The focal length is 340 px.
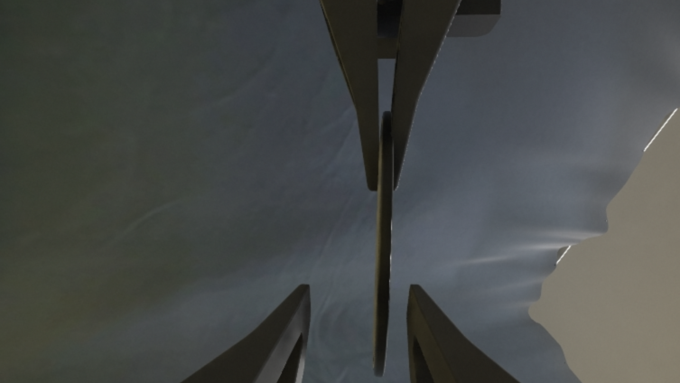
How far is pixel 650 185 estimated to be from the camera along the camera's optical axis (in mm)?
1527

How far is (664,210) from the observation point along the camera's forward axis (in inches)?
58.16

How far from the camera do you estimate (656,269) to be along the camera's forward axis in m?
1.481

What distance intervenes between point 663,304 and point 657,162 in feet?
2.018

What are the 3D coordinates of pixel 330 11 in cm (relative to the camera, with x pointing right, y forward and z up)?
(-0.3, 10.5, 5.5)

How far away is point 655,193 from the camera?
59.45 inches

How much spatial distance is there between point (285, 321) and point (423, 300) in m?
0.037

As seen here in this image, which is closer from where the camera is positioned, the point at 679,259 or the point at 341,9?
the point at 341,9

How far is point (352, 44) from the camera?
107 millimetres

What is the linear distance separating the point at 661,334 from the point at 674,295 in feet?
0.575

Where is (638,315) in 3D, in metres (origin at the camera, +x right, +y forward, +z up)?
(1.327, 1.520, -0.552)

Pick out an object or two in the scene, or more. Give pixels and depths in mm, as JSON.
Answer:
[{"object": "black coaster", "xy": [385, 147], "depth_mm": 115}]

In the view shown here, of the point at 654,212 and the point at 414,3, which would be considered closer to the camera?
the point at 414,3

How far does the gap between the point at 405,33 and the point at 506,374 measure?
0.310ft

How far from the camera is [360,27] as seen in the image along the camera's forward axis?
0.105 meters

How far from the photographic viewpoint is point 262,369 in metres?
0.065

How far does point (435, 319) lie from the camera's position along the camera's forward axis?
0.082 m

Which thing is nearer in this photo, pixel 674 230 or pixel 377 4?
pixel 377 4
